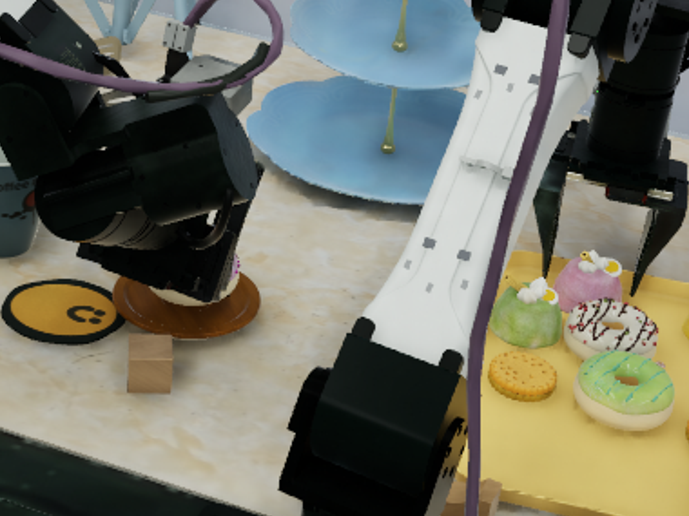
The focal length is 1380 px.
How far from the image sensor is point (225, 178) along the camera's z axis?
2.566 feet

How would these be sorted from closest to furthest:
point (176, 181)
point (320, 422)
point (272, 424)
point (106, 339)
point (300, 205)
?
point (320, 422) < point (176, 181) < point (272, 424) < point (106, 339) < point (300, 205)

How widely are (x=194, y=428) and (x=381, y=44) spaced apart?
1.530 ft

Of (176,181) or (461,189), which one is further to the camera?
(176,181)

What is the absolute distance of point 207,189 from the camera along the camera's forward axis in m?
0.79

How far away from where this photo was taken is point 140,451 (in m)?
0.88

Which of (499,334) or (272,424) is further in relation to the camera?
(499,334)

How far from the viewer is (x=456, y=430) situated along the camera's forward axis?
71.8 centimetres

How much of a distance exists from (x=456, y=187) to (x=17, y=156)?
249mm

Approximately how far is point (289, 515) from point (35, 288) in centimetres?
29.5

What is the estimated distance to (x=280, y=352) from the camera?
0.99 m

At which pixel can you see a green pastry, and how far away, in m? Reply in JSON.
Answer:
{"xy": [532, 305], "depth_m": 1.018}

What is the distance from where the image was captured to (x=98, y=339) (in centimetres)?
97.4

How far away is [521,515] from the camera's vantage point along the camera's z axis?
0.87m

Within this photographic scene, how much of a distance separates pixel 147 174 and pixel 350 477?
208mm

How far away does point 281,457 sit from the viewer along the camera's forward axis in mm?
890

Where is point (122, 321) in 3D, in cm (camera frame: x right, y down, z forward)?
(-16.1, 4.6, 99.5)

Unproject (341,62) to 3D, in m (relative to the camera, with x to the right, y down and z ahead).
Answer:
(-0.002, -0.170, 1.199)
